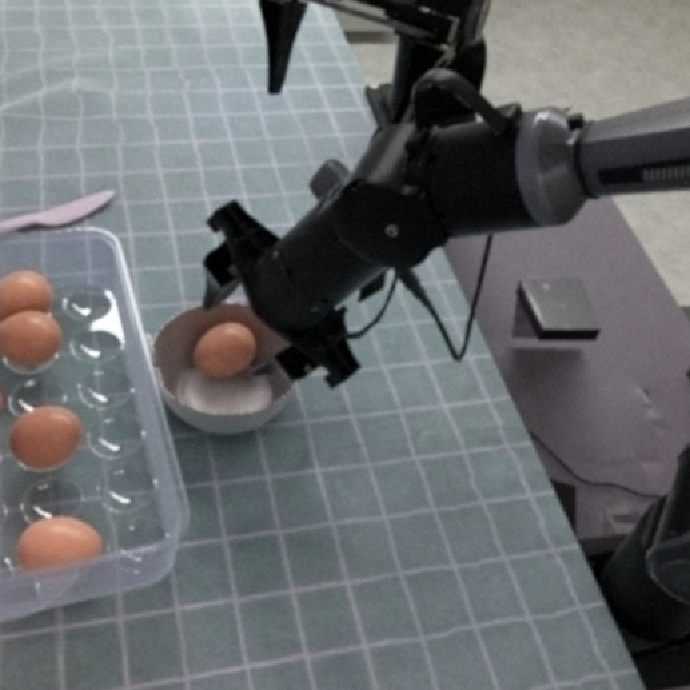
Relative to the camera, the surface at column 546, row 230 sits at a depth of 114.8 cm.
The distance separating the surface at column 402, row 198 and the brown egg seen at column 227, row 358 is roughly 28.8 cm.
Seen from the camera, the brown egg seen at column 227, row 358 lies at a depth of 69.7 cm.
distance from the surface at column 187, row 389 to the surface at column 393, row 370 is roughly 17.4 cm
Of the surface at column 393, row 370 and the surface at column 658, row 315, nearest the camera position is the surface at column 393, row 370.
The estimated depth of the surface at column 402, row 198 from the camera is 44.9 cm.
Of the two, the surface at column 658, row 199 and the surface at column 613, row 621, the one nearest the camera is the surface at column 613, row 621.
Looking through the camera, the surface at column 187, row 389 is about 70.8 cm away.
